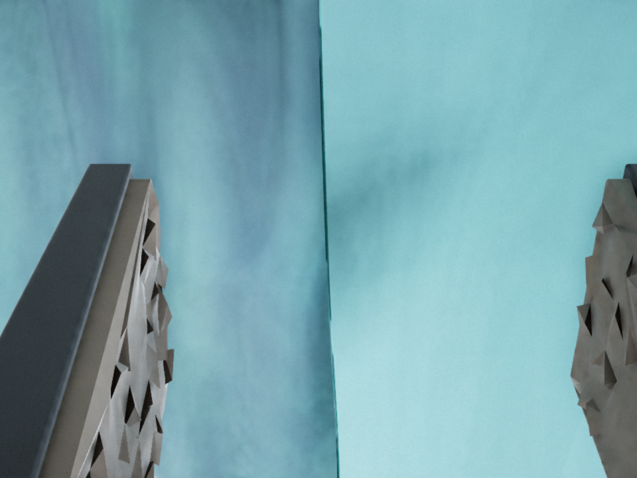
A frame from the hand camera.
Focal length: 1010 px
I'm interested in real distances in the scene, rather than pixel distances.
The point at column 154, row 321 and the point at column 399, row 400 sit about 0.050 m from each other.
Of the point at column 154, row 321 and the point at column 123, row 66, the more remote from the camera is the point at column 123, row 66.
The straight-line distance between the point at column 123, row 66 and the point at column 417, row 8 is 0.044 m.
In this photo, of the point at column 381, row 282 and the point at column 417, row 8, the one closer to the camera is the point at column 417, row 8.
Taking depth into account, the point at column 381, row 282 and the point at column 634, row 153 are 0.031 m apart.
